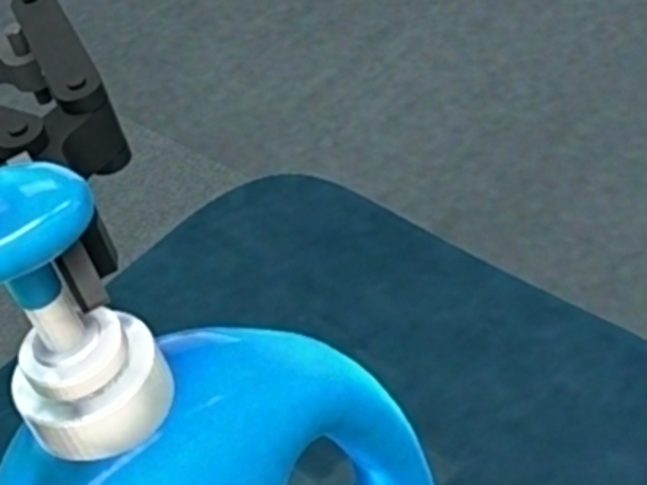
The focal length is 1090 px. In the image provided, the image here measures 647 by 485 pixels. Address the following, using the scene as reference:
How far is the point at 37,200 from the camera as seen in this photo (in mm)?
216

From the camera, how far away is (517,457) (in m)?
0.56

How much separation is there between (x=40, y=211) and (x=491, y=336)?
44.2cm

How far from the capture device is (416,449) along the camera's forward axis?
1.108 feet

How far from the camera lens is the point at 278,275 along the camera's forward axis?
2.275 feet

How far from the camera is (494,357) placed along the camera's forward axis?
614 mm

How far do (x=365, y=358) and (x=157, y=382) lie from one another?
0.39 m

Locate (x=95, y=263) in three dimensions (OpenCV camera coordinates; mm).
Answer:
(-51, 5, 239)

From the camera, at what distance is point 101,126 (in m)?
0.27

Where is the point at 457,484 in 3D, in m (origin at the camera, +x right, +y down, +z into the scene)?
(0.070, 0.125, 0.559)

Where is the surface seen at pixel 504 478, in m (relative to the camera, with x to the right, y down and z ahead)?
(0.093, 0.121, 0.557)

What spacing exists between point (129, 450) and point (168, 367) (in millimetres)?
26

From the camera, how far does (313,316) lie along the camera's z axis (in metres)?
0.66

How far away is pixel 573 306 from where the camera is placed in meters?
0.63

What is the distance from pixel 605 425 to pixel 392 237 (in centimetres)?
19.3

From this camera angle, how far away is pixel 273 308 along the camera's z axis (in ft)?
2.21
